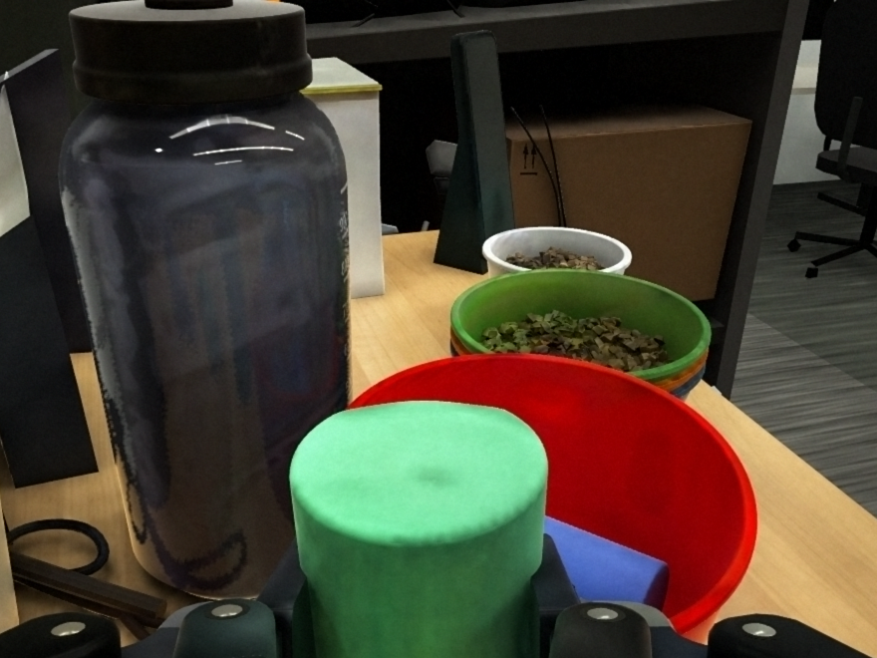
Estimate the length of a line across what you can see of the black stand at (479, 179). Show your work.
Actual size ≈ 17.0 cm
Opposite edges: (472, 273), (491, 31)
Apparent size = √((491 - 472)² + (273 - 31)²) = 243 px
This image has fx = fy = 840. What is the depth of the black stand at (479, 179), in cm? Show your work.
Depth = focal length × actual size / apparent size = 840 × 17.0 / 243 = 58.8 cm
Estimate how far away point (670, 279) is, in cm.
115.7
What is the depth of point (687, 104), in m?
1.19
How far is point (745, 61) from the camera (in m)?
1.09
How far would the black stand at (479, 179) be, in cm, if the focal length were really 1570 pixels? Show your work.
Depth = focal length × actual size / apparent size = 1570 × 17.0 / 243 = 109.8 cm
